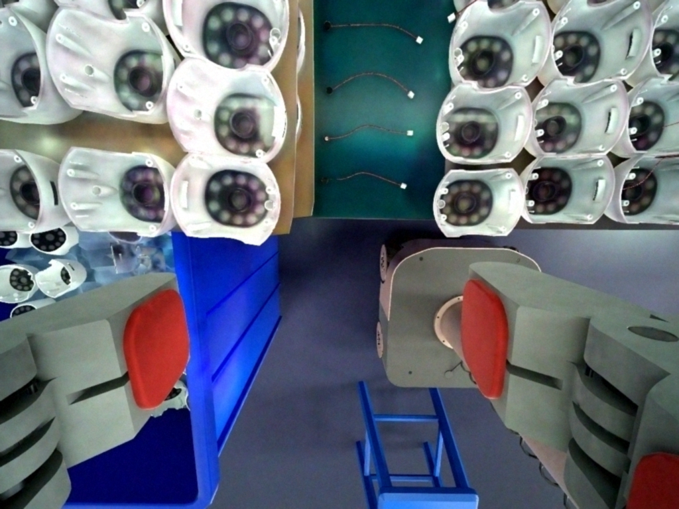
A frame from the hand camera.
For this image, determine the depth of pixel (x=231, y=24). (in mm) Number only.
202
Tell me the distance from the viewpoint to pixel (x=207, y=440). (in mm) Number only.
461
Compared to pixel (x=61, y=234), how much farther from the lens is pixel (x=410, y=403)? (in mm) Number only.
680
